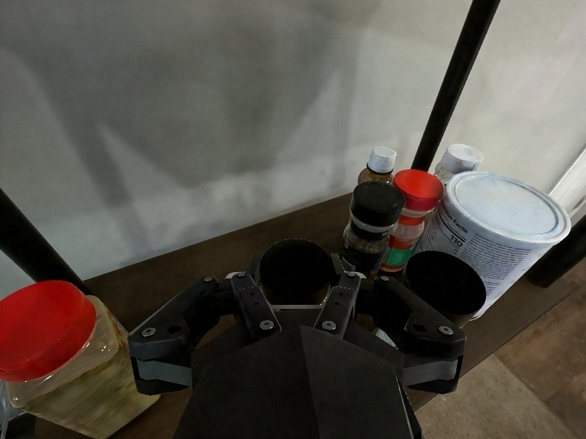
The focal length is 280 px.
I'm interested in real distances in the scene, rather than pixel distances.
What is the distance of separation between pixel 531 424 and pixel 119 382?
163.1cm

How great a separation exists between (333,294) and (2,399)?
1.588 feet

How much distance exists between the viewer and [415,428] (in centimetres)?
7.1

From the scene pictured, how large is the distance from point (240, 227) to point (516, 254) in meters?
0.443

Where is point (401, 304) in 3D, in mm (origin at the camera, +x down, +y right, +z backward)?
(42, 54, -138)

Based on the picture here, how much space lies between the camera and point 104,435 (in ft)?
0.752

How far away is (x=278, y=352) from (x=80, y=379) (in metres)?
0.180

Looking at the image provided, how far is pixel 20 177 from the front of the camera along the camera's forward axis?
0.343m

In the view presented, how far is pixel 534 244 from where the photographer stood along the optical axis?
227 millimetres

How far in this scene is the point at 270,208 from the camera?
570 millimetres

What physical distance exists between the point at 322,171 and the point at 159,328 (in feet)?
1.616

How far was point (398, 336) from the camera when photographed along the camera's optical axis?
142mm

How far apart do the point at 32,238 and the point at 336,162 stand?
47.9cm

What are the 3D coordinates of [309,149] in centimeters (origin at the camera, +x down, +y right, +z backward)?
(-13.3, 3.1, -52.2)

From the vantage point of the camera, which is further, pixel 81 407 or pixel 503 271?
pixel 503 271

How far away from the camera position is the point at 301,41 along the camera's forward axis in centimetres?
39.7

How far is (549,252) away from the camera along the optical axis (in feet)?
1.117

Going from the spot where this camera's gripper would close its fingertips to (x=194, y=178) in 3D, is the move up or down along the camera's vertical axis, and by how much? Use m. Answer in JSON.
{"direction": "up", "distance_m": 0.101}

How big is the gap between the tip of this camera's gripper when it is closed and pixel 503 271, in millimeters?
197

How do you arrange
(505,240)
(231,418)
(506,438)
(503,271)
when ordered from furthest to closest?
(506,438)
(503,271)
(505,240)
(231,418)

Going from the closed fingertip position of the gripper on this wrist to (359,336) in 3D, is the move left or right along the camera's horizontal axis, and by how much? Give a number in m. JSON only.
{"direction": "right", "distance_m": 0.027}

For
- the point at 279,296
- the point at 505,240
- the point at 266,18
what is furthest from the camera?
the point at 266,18

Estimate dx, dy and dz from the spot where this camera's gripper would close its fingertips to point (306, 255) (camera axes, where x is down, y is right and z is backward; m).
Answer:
(-0.007, 0.009, 0.002)

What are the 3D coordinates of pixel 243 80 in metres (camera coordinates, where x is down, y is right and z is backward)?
(-0.198, -0.070, -0.393)

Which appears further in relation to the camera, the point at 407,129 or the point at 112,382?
the point at 407,129

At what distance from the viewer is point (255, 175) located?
19.82 inches

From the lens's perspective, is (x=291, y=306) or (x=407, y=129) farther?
(x=407, y=129)
